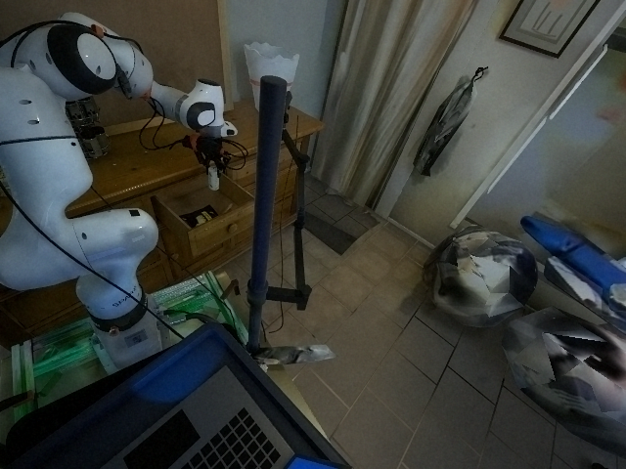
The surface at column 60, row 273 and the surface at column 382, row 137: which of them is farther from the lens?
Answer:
the surface at column 382, row 137
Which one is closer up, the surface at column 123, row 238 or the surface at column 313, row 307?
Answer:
the surface at column 123, row 238
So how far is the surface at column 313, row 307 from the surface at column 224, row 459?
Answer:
roughly 1.35 metres
